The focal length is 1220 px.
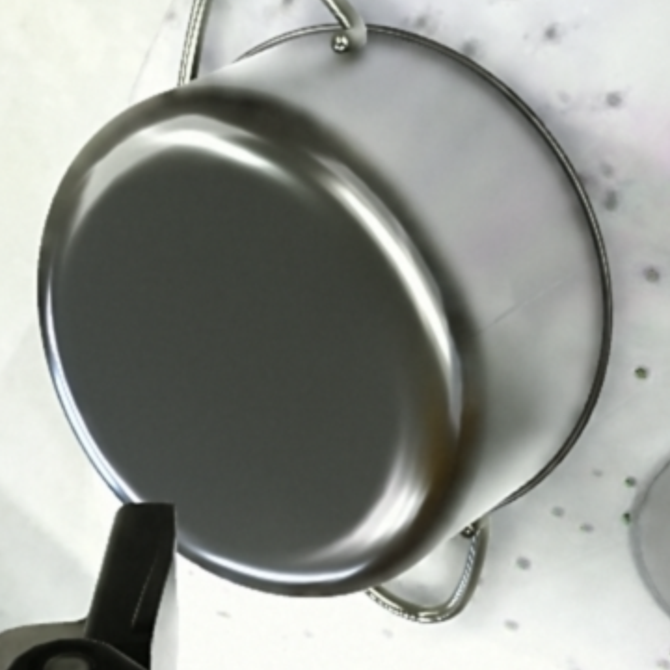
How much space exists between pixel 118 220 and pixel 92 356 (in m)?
0.036

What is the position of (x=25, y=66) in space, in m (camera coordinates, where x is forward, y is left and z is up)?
(1.129, 0.289, 0.251)

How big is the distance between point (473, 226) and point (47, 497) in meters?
1.147

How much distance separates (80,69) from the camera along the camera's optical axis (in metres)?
1.093

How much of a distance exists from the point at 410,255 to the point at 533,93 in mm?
63

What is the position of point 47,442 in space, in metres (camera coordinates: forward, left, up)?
(1.284, 0.307, -0.114)

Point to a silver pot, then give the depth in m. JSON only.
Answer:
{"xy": [376, 363], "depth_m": 0.235}

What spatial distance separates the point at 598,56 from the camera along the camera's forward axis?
0.257m

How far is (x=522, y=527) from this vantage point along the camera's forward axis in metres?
0.305

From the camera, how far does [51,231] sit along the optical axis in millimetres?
273

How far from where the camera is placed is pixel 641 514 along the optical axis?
284 mm

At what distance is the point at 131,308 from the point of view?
10.44 inches

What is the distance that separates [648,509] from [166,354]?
116mm

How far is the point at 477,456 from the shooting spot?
23.9cm

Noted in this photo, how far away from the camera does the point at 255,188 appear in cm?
23.7
